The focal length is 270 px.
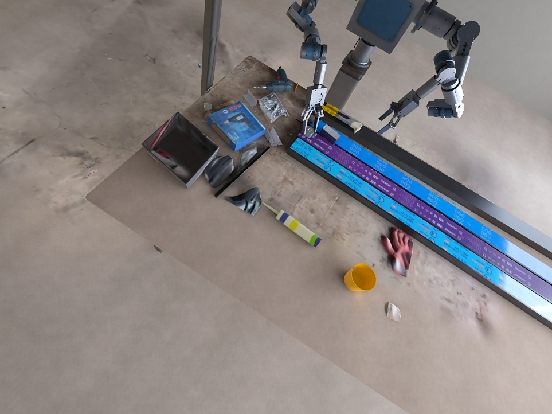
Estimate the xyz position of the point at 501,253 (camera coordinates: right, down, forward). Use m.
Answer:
(1.126, 0.230, 1.381)

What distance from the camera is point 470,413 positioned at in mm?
1038

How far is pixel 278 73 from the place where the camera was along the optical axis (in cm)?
158.8

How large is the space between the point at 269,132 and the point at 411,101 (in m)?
0.66

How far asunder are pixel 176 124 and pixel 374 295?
1166 millimetres

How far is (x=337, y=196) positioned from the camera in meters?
1.33

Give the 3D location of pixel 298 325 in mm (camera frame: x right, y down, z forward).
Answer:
(83, 446, 1019)

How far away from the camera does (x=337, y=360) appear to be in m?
1.00

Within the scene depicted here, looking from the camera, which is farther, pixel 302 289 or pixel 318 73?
pixel 318 73

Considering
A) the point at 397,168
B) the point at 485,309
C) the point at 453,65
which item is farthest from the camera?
the point at 397,168

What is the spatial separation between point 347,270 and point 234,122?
85.6 centimetres

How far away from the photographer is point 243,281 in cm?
103.9

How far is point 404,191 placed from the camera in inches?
54.90

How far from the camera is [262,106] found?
1.45 metres

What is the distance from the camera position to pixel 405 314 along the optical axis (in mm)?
1148

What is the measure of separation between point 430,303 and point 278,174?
0.88 meters

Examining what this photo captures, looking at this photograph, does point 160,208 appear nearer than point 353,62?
Yes
